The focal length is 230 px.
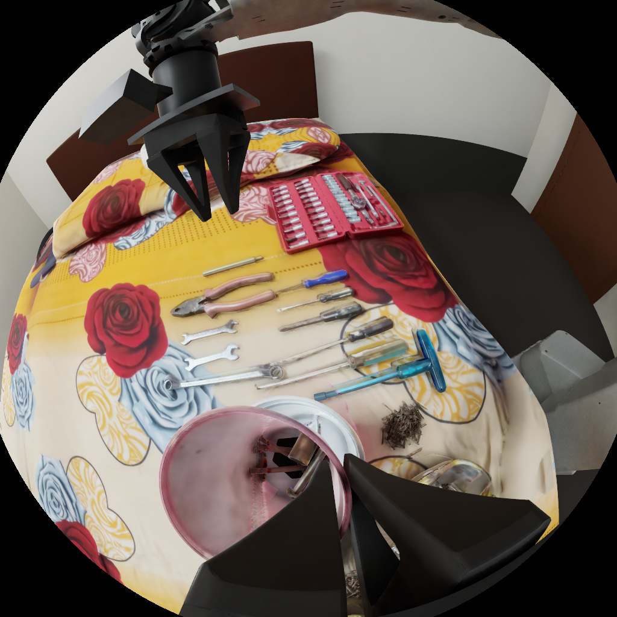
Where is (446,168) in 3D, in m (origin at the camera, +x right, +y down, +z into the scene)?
(0.977, -0.994, 1.209)

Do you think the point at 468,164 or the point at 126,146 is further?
the point at 468,164

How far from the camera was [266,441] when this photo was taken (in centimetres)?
13.9

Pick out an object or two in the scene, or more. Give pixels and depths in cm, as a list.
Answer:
- pliers (198, 308): 39.1 cm
- black handled screwdriver (332, 316): 35.9 cm
- large silver wrench (256, 374): 32.8 cm
- dark handled long screwdriver (352, 338): 34.0 cm
- large long screwdriver (399, 348): 31.9 cm
- blue handled screwdriver (311, 282): 38.9 cm

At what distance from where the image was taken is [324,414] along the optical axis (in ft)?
0.69

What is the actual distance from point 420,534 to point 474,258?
1.42 metres

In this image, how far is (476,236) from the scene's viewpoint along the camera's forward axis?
1136 millimetres

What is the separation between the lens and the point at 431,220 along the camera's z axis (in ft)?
3.99

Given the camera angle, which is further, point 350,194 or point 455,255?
point 455,255

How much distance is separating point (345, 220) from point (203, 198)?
33.1cm

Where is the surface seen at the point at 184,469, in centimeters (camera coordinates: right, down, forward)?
(-5.6, 7.3, 7.5)

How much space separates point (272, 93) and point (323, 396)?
1.14 meters

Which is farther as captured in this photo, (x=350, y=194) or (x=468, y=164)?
(x=468, y=164)

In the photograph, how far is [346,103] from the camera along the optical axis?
82.0 centimetres

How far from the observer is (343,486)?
0.207ft

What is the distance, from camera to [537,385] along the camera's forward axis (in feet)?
1.43

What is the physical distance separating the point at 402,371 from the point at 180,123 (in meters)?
0.38

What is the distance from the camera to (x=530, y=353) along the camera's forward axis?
47.9cm
